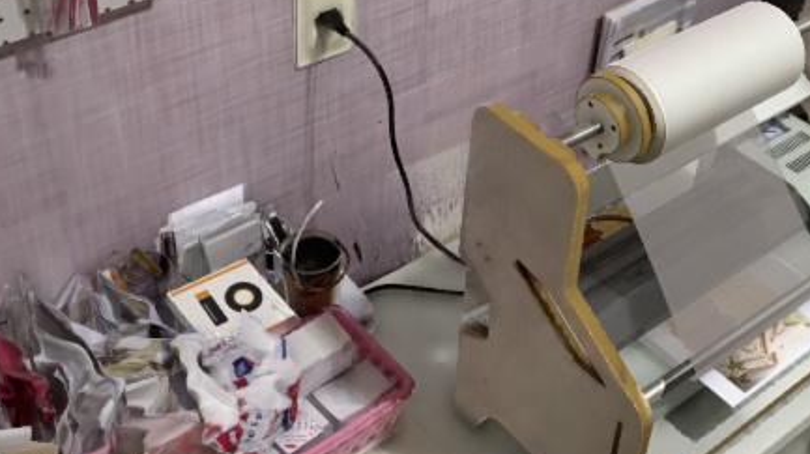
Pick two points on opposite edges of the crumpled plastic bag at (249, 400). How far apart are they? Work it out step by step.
Actual size ≈ 11.5 cm
Endpoints: (225, 340), (267, 445)
Size in pixels = √((267 - 225)² + (445 - 340)²) = 113 px
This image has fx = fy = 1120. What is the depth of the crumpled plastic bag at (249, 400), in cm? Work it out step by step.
Depth = focal length · actual size / size in pixels = 1120 · 11.5 / 113 = 114.0 cm
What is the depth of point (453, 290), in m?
1.397
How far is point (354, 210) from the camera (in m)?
1.500
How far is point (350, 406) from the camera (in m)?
1.171
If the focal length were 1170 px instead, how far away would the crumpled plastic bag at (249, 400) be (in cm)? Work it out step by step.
Depth = focal length · actual size / size in pixels = 1170 · 11.5 / 113 = 119.1 cm
